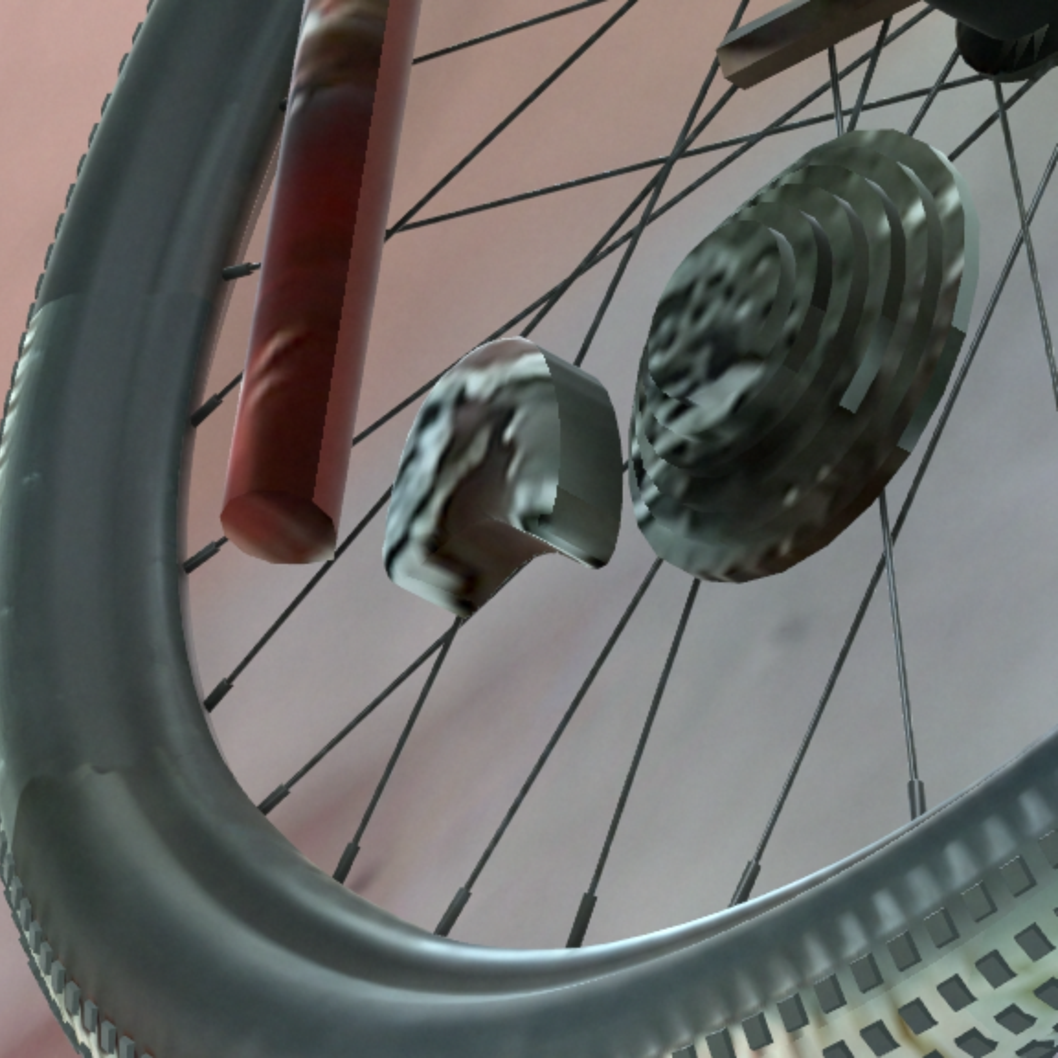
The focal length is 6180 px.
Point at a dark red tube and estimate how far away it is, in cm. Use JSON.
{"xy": [311, 416], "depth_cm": 160.0}
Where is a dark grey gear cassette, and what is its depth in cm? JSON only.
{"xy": [827, 386], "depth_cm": 142.1}
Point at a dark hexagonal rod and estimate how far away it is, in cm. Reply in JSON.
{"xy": [757, 61], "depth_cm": 151.1}
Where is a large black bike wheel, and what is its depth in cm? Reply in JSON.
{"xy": [122, 871], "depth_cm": 156.8}
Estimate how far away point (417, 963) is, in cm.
147.0
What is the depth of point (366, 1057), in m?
1.437
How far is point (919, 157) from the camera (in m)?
1.448
